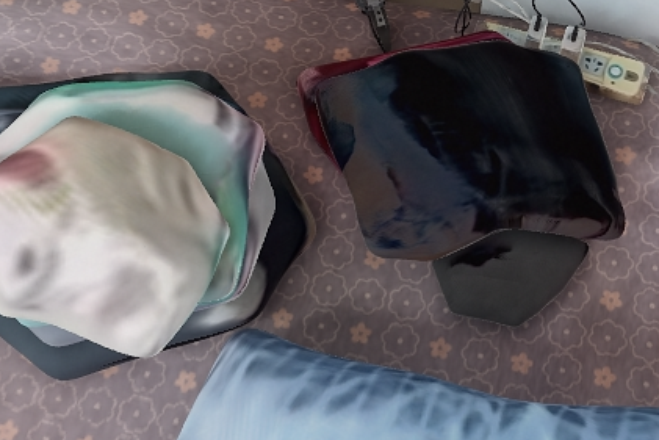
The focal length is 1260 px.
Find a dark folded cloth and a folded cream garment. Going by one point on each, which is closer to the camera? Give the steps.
Dark folded cloth: pixel (443, 138), depth ~ 157.9 cm
Folded cream garment: pixel (127, 257), depth ~ 135.6 cm
Compare the depths: 135.6 < 157.9
Answer: folded cream garment
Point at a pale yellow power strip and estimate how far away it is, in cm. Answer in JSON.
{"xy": [601, 72], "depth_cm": 168.1}
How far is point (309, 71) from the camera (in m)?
1.679
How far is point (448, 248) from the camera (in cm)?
150.9
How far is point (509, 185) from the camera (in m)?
1.534
